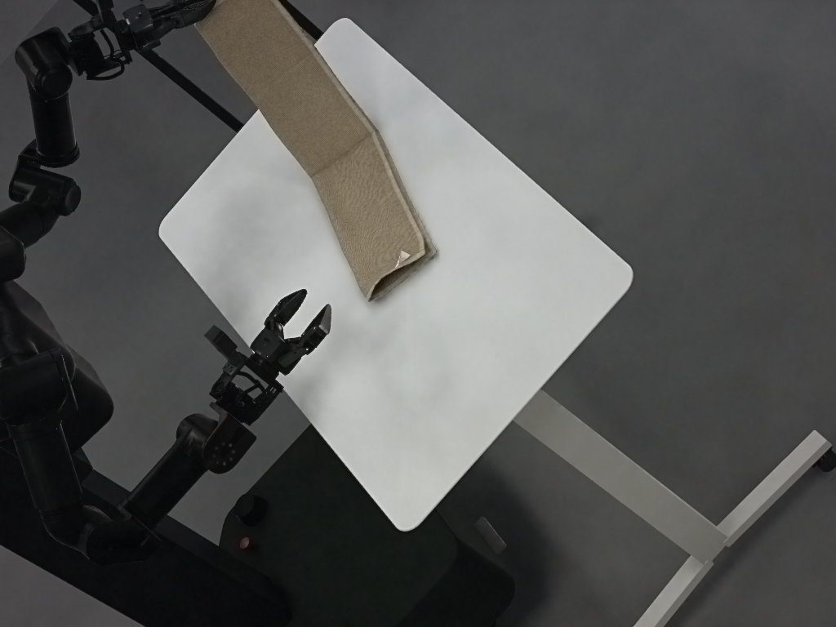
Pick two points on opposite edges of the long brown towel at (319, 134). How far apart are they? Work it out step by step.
Actual size ≈ 16.3 cm
Endpoints: (291, 153), (361, 109)
Size in the image = √((361 − 291)² + (153 − 109)²) = 83 px
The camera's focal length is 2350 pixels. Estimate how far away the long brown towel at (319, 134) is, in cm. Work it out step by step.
Distance from the camera = focal length × actual size ÷ size in the image = 2350 × 16.3 ÷ 83 = 461.5 cm
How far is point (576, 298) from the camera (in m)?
4.010
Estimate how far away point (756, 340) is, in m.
4.790
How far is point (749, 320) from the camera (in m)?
4.830
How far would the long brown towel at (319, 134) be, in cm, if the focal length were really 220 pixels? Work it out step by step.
Distance from the camera = focal length × actual size ÷ size in the image = 220 × 16.3 ÷ 83 = 43.2 cm
